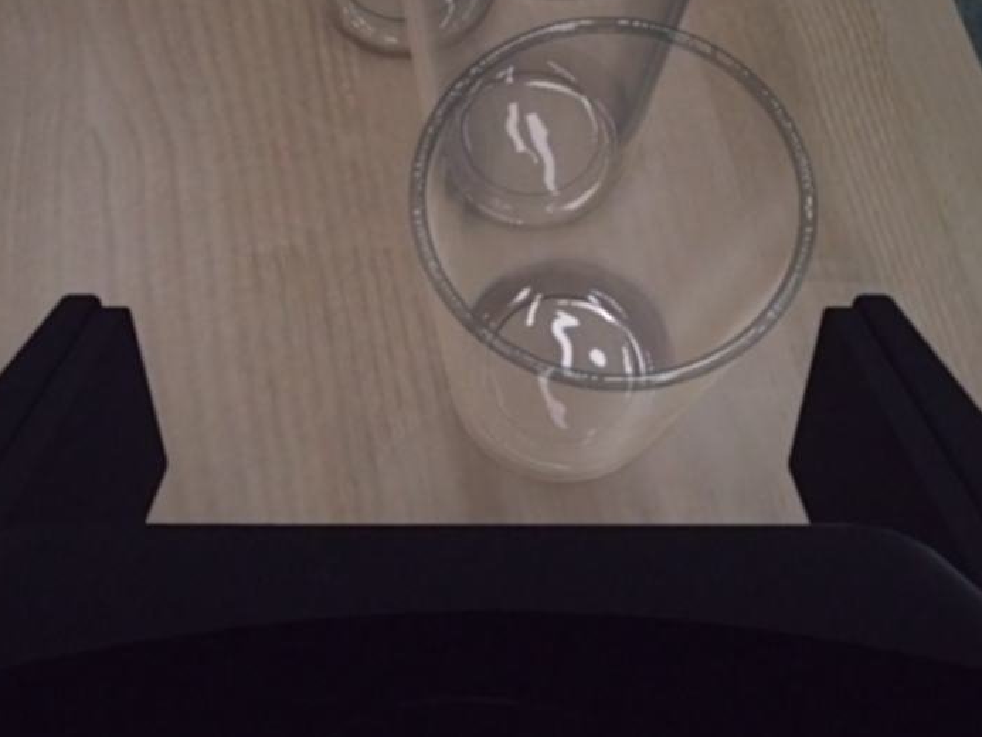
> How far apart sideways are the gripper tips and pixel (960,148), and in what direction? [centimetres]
I'd say 13.7 centimetres right.
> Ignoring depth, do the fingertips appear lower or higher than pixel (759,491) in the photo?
In the photo, the fingertips appear higher than pixel (759,491).
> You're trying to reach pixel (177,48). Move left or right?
Left, I think.
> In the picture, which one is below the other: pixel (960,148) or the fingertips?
In the picture, the fingertips are below pixel (960,148).
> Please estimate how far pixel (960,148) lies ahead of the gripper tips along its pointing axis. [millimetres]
Roughly 173 millimetres ahead of the tips.
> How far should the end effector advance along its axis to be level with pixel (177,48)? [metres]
It's 0.199 metres.
